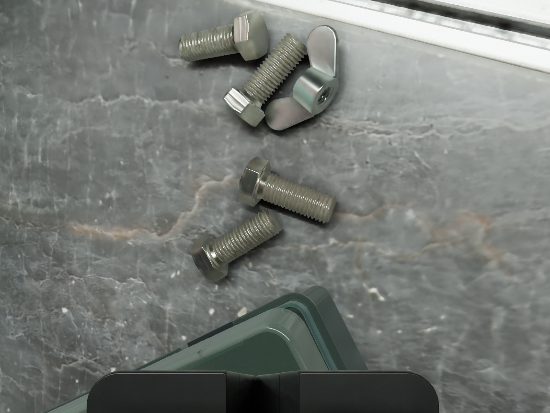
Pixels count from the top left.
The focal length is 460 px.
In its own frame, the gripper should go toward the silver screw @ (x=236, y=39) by 0.01m to the left and 0.15m up.
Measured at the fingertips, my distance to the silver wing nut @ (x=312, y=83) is 0.14m.
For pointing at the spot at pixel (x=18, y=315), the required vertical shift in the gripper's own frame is down.
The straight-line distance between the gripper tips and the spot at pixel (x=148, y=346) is 0.14m.
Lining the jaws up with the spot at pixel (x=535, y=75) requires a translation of 0.12m to the right and 0.12m up.
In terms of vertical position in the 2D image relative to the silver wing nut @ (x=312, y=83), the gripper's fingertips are further down.
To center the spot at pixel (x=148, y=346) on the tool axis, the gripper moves 0.06m to the left and 0.02m down.
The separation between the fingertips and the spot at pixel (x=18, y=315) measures 0.23m.
